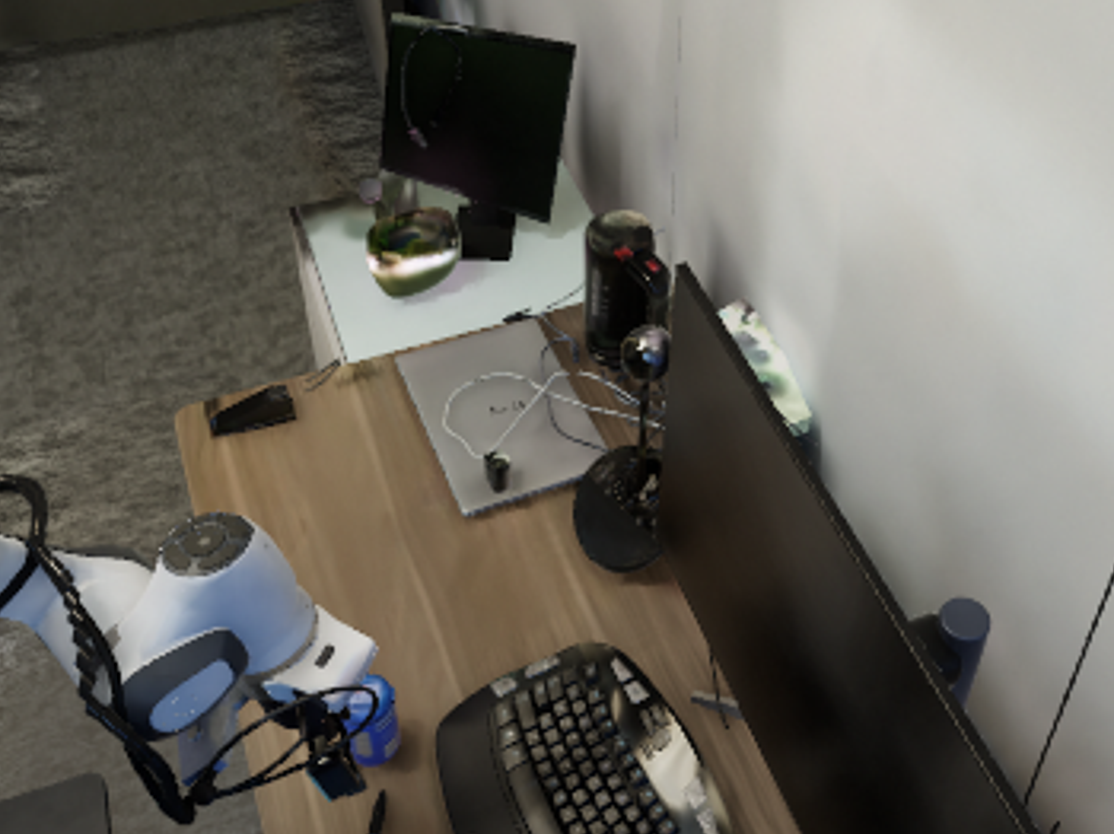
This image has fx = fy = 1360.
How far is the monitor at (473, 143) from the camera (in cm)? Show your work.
True size: about 30.2 cm
Edge pixels: (382, 129), (559, 156)
Size in pixels = sqrt((559 - 382)^2 + (156 - 129)^2) = 179 px
Depth = focal length * true size / size in pixels = 1360 * 30.2 / 179 = 229.5 cm
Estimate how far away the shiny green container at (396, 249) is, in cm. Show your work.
True size: about 15.8 cm
Edge pixels: (369, 263), (461, 240)
Size in pixels = sqrt((461 - 369)^2 + (263 - 240)^2) = 95 px
Depth = focal length * true size / size in pixels = 1360 * 15.8 / 95 = 226.2 cm
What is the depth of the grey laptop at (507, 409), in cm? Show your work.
True size: about 20.3 cm
Edge pixels: (433, 442), (569, 383)
Size in pixels = sqrt((569 - 433)^2 + (442 - 383)^2) = 148 px
Depth = focal length * true size / size in pixels = 1360 * 20.3 / 148 = 186.5 cm
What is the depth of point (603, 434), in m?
1.845
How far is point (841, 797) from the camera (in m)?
1.207
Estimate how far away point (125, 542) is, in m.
2.552
